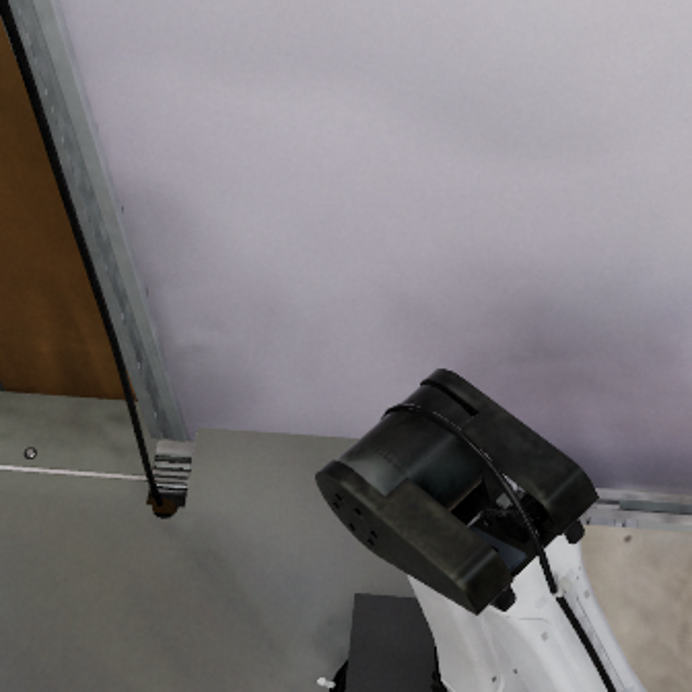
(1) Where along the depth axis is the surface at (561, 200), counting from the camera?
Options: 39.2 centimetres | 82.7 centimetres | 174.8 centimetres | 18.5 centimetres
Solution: 82.7 centimetres
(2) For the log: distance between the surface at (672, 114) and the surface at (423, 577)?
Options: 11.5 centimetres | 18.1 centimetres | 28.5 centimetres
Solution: 28.5 centimetres
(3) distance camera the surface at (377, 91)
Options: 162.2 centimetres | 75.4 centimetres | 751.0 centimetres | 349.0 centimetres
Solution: 75.4 centimetres
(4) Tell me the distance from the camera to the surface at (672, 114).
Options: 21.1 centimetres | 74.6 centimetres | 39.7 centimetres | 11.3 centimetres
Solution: 74.6 centimetres
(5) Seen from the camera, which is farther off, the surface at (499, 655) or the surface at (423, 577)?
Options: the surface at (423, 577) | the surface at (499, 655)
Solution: the surface at (499, 655)
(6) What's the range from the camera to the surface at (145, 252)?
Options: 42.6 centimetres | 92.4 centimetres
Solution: 92.4 centimetres
